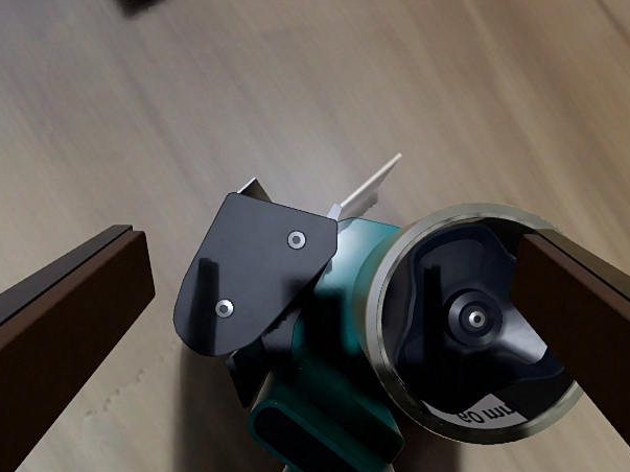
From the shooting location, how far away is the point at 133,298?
0.078 metres

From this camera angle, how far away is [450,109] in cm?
22.4

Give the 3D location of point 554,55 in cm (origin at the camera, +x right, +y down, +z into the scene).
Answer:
(13.3, -10.0, 22.7)

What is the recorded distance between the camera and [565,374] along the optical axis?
15.0cm

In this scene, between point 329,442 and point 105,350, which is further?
point 329,442

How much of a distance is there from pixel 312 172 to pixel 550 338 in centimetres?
16.7

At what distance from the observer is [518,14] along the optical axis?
0.229 meters

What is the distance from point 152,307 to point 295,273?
0.110 meters

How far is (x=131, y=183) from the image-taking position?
0.222m

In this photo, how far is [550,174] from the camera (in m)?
0.221

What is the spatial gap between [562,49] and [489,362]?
181mm

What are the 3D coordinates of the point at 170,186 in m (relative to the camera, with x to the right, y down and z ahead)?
(-0.077, -0.026, 0.222)

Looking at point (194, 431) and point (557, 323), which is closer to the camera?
point (557, 323)

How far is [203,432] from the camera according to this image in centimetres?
21.2

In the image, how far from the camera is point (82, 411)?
21.3 cm

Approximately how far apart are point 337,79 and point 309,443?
0.180 meters

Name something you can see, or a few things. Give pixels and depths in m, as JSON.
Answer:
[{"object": "teal tape dispenser", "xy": [333, 419], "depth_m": 0.168}]

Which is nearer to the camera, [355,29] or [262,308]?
[262,308]
